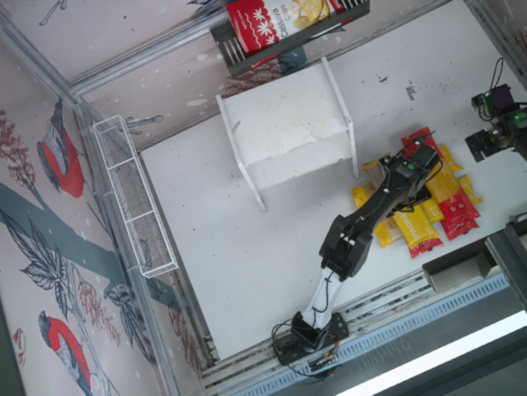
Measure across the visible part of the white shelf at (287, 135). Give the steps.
Physical size: about 29.1 cm
Edge pixels: (234, 155), (349, 114)
Size in pixels = sqrt((349 - 234)^2 + (155 - 114)^2) = 122 px
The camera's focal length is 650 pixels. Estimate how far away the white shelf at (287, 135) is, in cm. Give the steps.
Distance from the camera = focal length * physical size / size in pixels = 650 * 29.1 / 122 = 155.0 cm
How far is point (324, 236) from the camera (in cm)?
182.5
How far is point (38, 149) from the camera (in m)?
1.339
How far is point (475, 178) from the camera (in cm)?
179.1
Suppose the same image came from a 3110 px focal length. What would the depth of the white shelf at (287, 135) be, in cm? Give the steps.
Distance from the camera = focal length * physical size / size in pixels = 3110 * 29.1 / 122 = 741.8 cm
